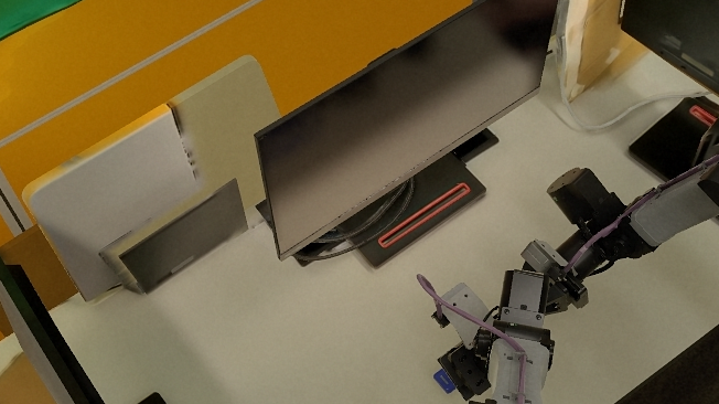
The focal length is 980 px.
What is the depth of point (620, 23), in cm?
163.5
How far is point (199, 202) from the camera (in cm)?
141.3
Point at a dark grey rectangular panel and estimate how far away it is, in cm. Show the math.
Position in the image: (204, 240)
Edge pixels: (133, 275), (242, 203)
Size in the image = √((242 - 133)² + (275 - 203)²) = 131 px
Real size ≈ 19.3 cm
Distance from the camera = focal length · real size / size in the image = 980 · 19.3 / 131 = 144.4 cm
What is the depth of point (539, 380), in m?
1.014
